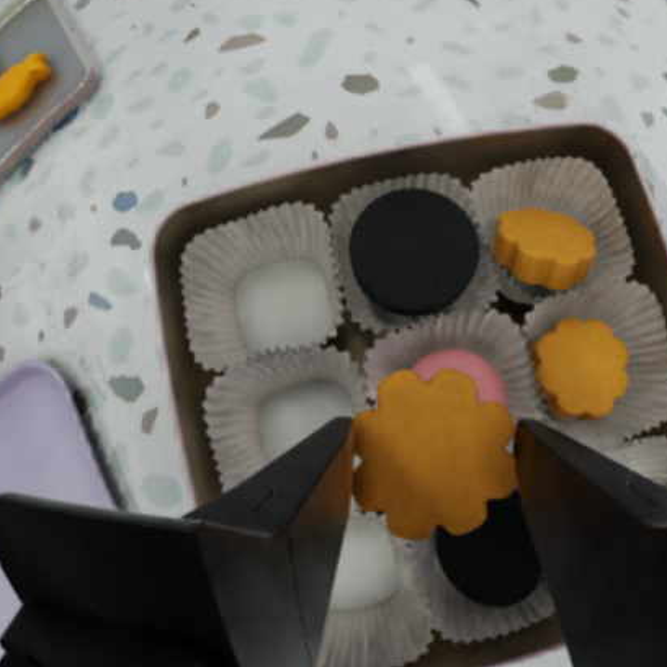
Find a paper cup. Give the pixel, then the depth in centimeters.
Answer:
(262, 301), 20.5 centimeters

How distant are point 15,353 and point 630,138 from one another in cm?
34.3

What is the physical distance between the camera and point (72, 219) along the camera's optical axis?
230 mm

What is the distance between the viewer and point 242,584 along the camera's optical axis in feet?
0.144

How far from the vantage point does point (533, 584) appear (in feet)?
0.448

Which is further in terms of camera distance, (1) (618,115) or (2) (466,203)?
(1) (618,115)

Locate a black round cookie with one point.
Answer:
[420, 249]

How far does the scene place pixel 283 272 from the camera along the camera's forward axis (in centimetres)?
20.6

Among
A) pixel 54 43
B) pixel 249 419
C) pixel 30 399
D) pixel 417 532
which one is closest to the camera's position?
pixel 417 532

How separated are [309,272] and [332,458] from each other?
13.2 centimetres

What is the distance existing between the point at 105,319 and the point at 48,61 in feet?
0.673

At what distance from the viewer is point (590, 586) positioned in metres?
0.062

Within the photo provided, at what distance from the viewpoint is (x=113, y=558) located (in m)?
0.038

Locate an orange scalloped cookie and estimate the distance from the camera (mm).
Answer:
(407, 461), 105 mm

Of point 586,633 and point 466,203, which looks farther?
point 466,203

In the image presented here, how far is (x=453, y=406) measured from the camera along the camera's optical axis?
0.348 ft

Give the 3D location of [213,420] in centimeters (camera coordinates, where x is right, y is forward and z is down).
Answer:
(-4.4, 16.9, 3.1)

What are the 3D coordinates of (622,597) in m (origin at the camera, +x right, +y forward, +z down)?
(0.041, 0.053, 0.038)

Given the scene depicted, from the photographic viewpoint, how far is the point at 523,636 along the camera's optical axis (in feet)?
0.444

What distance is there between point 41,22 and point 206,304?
0.302 metres
